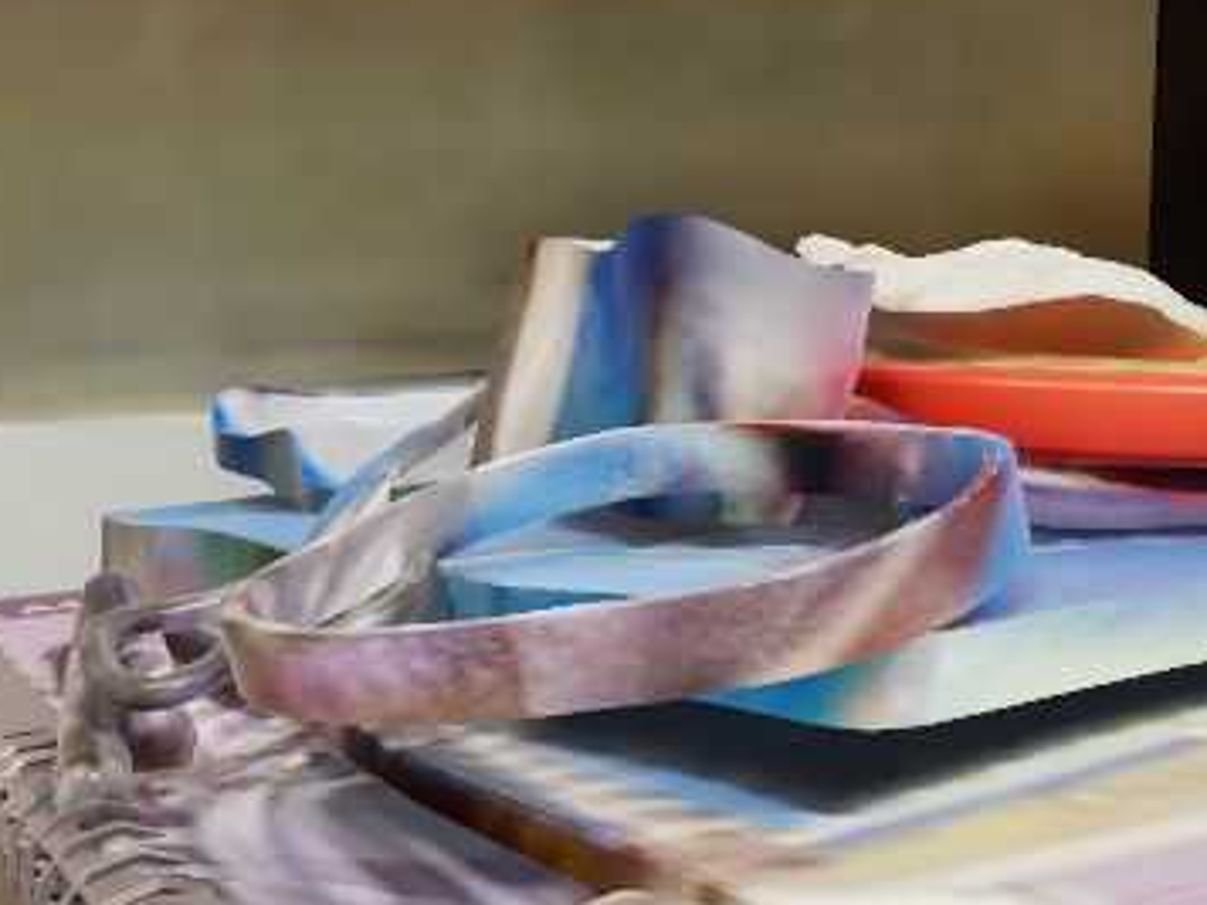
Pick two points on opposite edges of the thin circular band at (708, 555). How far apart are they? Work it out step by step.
Real size ≈ 7.2 cm
Edge pixels: (221, 625), (1023, 510)
Apparent size = √((1023 - 221)² + (625 - 510)²) = 810 px
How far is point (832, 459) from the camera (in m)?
0.175
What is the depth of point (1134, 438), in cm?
17.0
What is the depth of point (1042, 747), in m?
0.157
